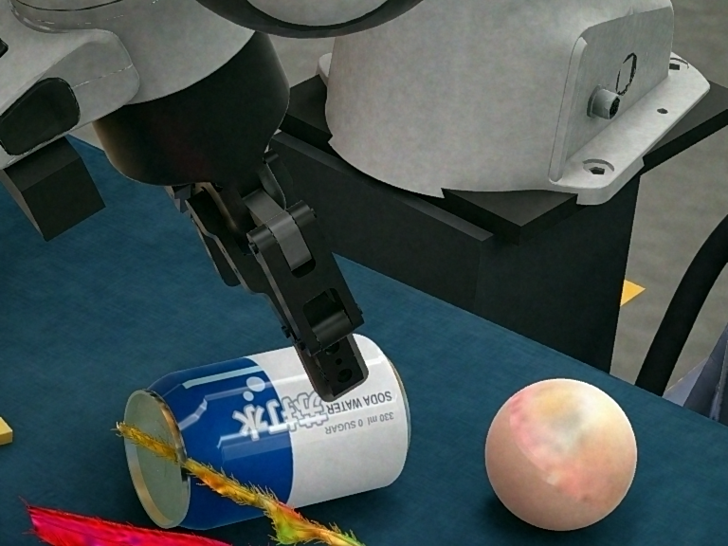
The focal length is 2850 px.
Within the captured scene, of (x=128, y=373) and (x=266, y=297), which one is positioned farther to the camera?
(x=128, y=373)

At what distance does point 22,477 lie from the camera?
3.939 feet

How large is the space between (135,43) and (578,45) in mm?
434

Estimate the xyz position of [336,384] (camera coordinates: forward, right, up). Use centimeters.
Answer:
(111.2, -1.1, -4.3)

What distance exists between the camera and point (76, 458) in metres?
1.215

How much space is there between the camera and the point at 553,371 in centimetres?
130.5

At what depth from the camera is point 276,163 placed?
109.4 centimetres

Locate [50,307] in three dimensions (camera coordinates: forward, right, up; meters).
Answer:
(1.315, -0.144, -0.016)

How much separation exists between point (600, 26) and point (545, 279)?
138mm

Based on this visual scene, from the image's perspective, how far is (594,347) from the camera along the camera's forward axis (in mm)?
1545

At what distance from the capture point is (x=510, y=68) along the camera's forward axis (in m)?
1.399

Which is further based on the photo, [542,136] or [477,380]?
[542,136]

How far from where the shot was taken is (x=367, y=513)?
3.936 ft

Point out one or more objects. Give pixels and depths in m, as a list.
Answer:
- colourful feather shuttlecock (283,525): 1.111 m
- pink ball (544,467): 1.165 m

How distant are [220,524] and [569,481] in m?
0.143

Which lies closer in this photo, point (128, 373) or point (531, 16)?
point (128, 373)

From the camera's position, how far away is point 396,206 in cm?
143.3

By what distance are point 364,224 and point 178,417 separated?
32.9 cm
